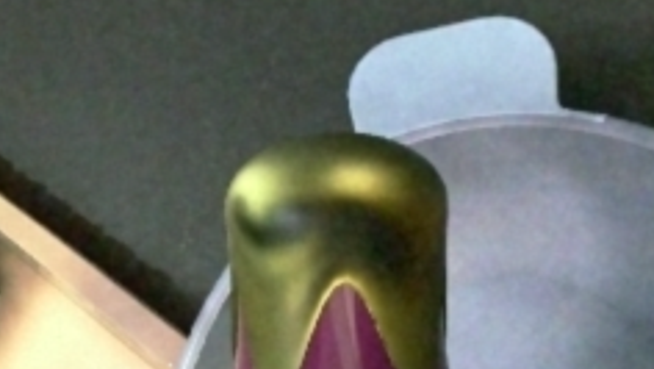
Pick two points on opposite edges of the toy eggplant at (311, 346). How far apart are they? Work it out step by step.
Physical size ≈ 2.2 cm
Opposite edges: (232, 346), (446, 346)
Size in the image = 446 − 232 = 214 px
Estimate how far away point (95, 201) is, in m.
0.194
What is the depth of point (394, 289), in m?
0.061
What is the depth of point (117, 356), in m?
0.176
